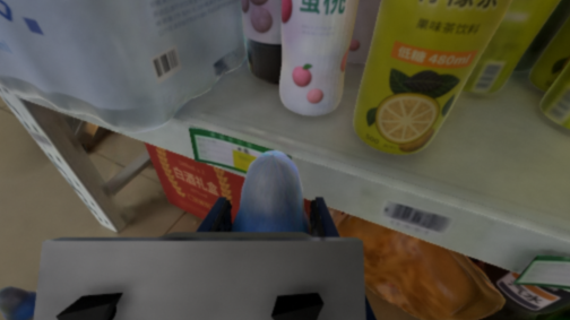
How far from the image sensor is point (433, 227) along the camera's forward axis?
203 mm

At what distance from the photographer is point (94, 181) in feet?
1.58

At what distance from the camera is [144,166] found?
59.3cm

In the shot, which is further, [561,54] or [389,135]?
[561,54]

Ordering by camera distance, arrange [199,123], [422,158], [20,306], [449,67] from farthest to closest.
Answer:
1. [20,306]
2. [199,123]
3. [422,158]
4. [449,67]

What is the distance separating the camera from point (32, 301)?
0.34m

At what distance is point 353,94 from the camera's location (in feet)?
0.94

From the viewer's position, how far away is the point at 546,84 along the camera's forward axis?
0.29m

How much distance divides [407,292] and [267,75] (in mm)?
395

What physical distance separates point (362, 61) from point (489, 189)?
8.13 inches

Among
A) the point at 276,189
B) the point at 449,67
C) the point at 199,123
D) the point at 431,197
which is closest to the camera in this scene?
the point at 276,189

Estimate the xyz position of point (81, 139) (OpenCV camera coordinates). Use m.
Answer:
(-0.547, -0.055, 0.722)

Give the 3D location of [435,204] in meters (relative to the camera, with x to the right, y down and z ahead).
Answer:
(0.106, 0.031, 0.187)

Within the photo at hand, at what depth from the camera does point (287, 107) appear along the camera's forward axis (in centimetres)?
25.4

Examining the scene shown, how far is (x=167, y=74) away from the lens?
212 millimetres

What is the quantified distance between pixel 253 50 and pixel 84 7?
14.8 centimetres

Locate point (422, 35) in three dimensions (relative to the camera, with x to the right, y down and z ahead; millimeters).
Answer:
(78, -70, 152)

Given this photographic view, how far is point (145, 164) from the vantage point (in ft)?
1.95

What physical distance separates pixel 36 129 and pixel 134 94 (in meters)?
0.31

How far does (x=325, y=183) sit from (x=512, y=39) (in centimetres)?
22.5

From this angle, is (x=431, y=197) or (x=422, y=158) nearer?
(x=431, y=197)

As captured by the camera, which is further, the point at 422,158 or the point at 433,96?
the point at 422,158

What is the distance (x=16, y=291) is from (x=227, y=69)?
1.230 ft
